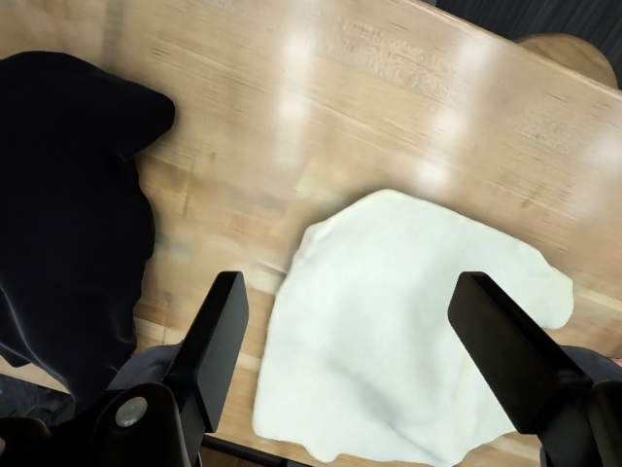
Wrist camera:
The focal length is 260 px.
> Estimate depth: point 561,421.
Approx. 5.2 cm
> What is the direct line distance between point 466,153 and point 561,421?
Approx. 21.9 cm
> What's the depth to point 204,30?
Approx. 20.2 cm
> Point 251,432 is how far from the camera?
Approx. 40.6 cm
